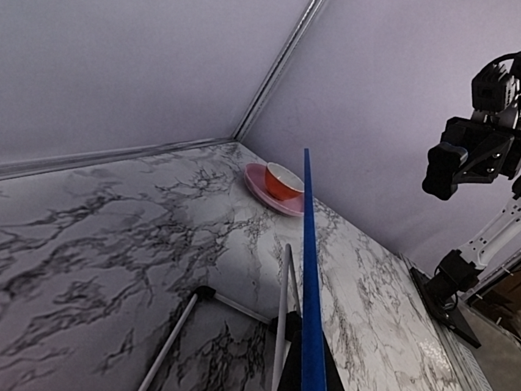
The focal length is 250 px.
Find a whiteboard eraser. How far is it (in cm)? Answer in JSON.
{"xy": [440, 158], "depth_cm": 30.0}
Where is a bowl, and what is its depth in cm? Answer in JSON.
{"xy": [279, 186], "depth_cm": 56.7}
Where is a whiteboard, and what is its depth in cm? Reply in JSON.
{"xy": [312, 342], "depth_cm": 6.0}
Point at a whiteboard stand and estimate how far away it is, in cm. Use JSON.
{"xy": [284, 330], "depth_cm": 16.2}
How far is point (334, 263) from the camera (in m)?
0.536
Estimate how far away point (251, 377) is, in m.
0.243
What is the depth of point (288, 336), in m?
0.299
